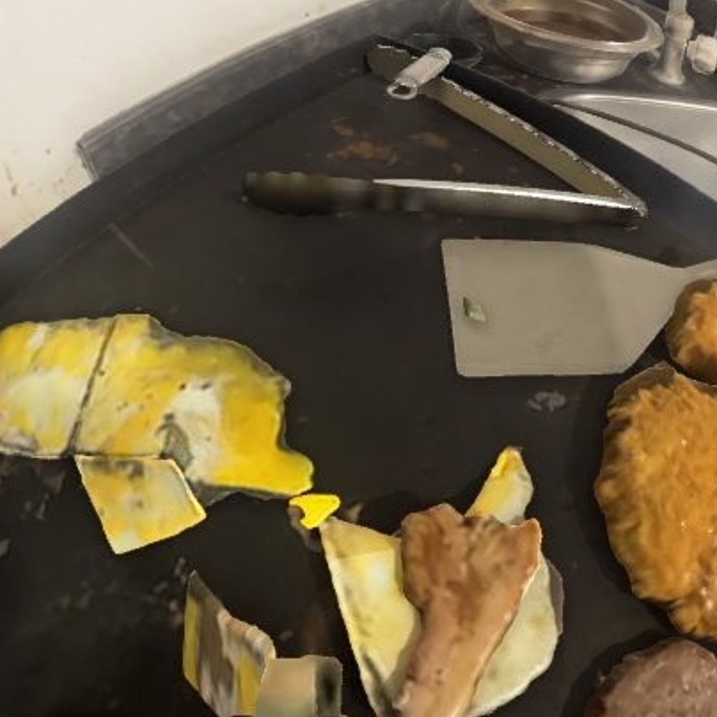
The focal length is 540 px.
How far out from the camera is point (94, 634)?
223 millimetres

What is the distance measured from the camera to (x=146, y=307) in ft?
1.099

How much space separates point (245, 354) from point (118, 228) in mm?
171

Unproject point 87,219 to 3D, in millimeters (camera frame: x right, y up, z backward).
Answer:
(-202, 107, -361)

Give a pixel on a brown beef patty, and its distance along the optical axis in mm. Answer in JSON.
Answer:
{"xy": [668, 712], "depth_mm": 185}

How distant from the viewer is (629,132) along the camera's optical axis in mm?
533

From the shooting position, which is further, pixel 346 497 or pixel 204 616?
pixel 346 497

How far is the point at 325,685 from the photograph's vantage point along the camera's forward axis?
7.7 centimetres

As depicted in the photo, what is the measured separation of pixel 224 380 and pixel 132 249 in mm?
146

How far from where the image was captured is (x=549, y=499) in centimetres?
26.1

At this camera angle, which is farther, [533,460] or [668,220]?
[668,220]

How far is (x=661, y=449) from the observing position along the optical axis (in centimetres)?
24.3

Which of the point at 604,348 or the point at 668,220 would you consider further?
the point at 668,220

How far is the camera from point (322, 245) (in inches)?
14.14

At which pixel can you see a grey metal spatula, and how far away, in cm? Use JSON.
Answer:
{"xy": [508, 286], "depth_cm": 33.3}

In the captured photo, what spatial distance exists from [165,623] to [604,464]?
0.234 meters

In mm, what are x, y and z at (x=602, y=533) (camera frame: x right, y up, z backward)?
(127, -88, -249)

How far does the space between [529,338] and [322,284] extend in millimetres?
133

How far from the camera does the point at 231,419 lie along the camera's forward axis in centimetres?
28.5
